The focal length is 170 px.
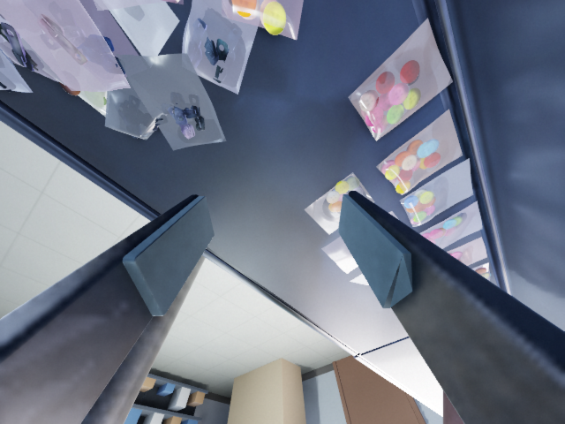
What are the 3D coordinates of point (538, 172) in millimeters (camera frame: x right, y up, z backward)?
(211, 32, -139)

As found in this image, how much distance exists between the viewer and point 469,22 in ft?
0.38

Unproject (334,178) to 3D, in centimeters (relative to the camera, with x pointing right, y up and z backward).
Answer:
(5.5, 3.5, -18.0)

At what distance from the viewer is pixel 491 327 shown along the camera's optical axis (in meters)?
0.03

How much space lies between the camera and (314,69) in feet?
0.44

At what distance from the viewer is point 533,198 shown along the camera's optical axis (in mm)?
156

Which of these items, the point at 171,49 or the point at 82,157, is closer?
the point at 171,49

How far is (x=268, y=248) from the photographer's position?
0.22 m

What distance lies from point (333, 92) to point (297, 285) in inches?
9.76

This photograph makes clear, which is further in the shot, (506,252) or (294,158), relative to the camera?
(506,252)

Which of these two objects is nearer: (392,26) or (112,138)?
(392,26)

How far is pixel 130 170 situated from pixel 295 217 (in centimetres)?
17.7

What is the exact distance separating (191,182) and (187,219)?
133 millimetres

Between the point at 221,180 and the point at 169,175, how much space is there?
0.167 ft

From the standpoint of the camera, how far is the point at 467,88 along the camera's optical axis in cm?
14.4

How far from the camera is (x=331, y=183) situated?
18.3cm

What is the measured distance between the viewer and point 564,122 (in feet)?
0.35
